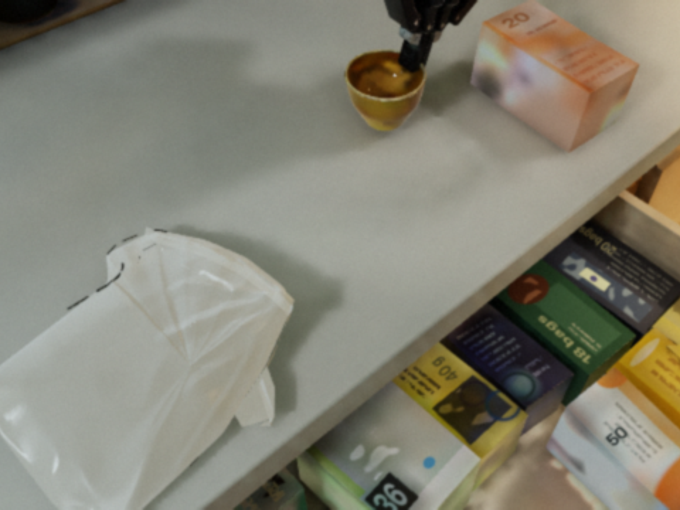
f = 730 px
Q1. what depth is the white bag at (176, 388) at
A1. About 18.3 in

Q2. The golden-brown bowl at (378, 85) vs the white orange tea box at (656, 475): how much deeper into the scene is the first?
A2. About 3.5 in

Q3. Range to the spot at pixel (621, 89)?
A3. About 25.2 in

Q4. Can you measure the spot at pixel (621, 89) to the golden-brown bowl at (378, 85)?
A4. About 8.6 in

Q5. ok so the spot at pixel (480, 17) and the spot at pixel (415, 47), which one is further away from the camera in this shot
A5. The spot at pixel (480, 17)

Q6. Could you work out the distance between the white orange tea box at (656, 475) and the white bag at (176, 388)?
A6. About 15.5 in

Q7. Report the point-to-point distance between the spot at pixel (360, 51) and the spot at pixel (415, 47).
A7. About 4.9 in

